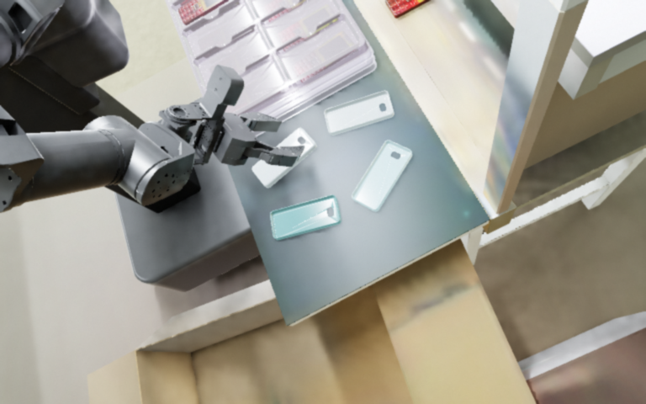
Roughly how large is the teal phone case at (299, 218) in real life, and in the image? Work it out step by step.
Real span ≈ 13.9 cm
Edge pixels: (271, 226), (338, 208)
Span in pixels = √((338 - 271)² + (226 - 208)²) = 69 px
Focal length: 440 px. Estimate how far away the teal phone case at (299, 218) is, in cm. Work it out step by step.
Depth = focal length × real span / span in pixels = 440 × 13.9 / 69 = 88.6 cm
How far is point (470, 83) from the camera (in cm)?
86.8
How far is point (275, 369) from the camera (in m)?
1.137
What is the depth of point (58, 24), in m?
0.760
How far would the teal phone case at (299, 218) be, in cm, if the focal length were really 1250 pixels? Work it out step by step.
Depth = focal length × real span / span in pixels = 1250 × 13.9 / 69 = 251.8 cm
